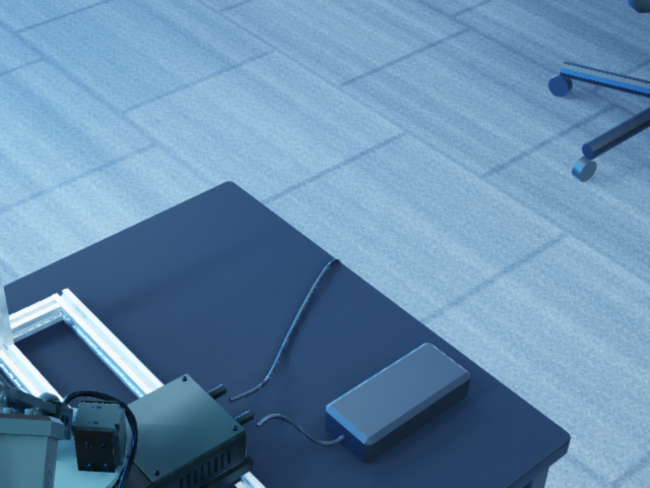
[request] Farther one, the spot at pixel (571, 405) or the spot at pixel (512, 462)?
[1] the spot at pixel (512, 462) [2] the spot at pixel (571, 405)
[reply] 2
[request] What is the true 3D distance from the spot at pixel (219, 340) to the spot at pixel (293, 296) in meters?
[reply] 0.1 m.
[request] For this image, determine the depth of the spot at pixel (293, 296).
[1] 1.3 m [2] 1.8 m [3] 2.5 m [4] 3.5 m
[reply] 1
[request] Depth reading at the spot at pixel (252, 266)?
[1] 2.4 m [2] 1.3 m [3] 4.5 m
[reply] 2
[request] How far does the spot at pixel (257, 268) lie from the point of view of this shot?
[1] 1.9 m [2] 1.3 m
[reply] 2
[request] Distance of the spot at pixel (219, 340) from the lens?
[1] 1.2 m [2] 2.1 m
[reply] 1
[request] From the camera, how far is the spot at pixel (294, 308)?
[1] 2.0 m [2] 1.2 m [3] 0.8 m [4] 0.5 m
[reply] 2
